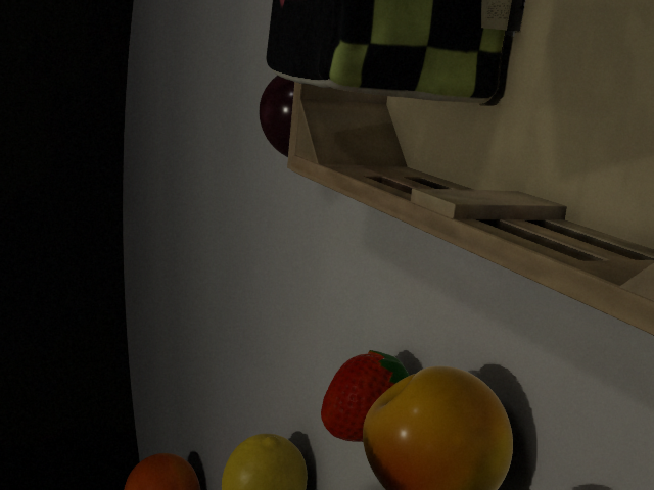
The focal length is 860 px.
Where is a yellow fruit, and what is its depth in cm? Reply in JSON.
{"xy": [453, 439], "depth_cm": 32.4}
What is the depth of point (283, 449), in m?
0.537
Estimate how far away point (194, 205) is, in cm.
80.0
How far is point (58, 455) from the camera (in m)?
1.315
